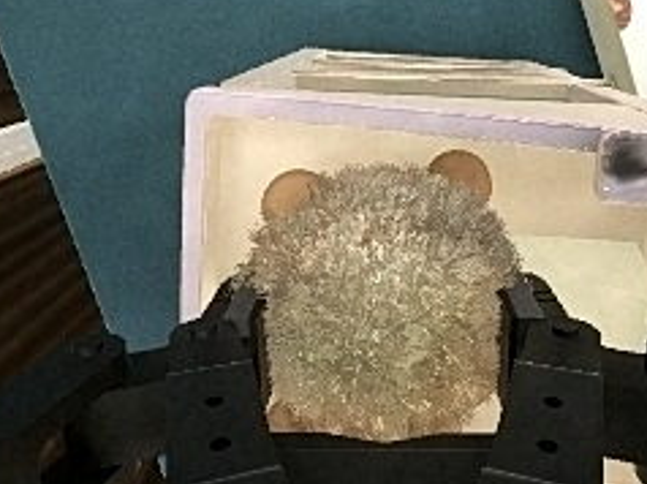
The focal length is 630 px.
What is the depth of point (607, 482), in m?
0.158
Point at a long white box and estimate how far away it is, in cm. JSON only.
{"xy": [629, 17], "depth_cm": 31.9}
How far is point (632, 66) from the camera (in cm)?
32.4
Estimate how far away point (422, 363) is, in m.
0.123
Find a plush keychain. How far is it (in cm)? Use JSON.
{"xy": [362, 273], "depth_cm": 12.2}
